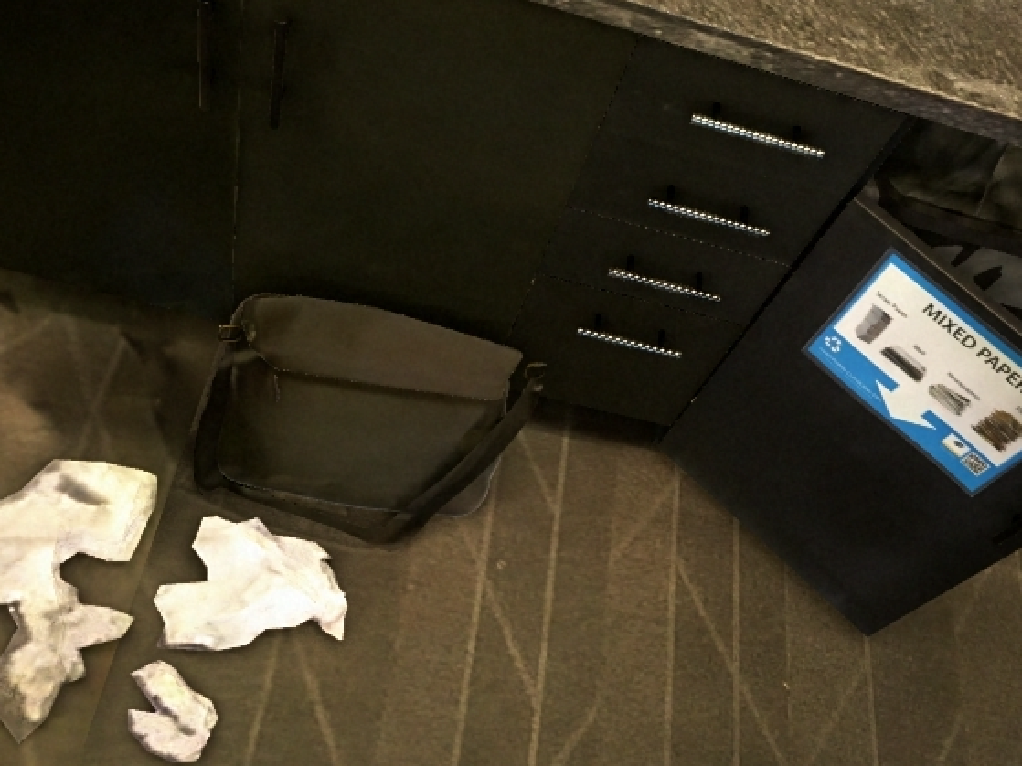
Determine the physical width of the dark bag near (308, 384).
0.42m
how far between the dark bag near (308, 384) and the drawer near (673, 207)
0.59m
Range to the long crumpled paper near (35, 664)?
1.36m
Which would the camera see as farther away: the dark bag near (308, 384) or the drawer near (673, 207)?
the dark bag
